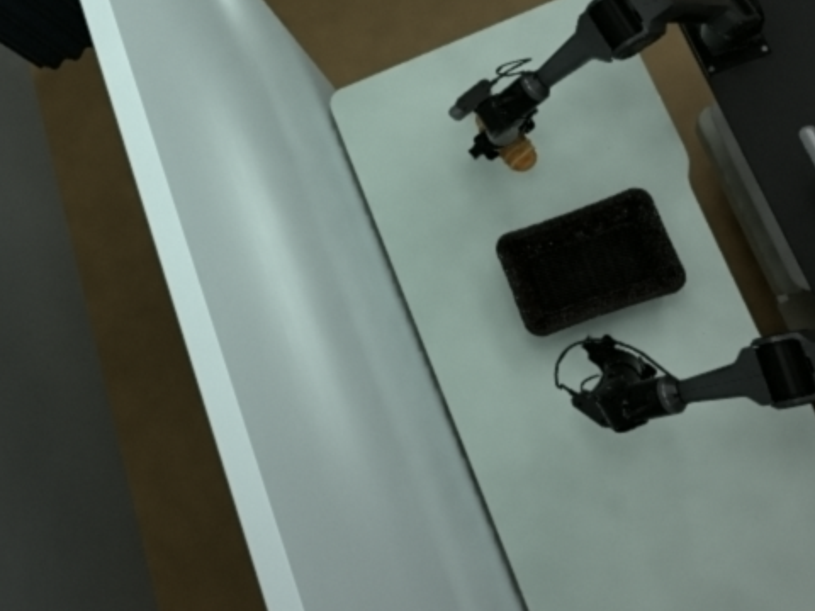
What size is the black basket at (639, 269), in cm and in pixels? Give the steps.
True span ≈ 29.4 cm
Edge pixels: (511, 291), (668, 234)
Span in the image = √((668 - 511)² + (291 - 234)²) = 167 px
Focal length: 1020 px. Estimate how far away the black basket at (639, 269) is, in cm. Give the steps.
Depth = focal length · true span / span in the image = 1020 · 29.4 / 167 = 179.6 cm
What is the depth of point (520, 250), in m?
1.959
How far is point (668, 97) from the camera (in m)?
2.717
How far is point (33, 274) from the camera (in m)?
2.874
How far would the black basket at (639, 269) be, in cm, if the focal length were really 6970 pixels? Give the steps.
Depth = focal length · true span / span in the image = 6970 · 29.4 / 167 = 1227.1 cm
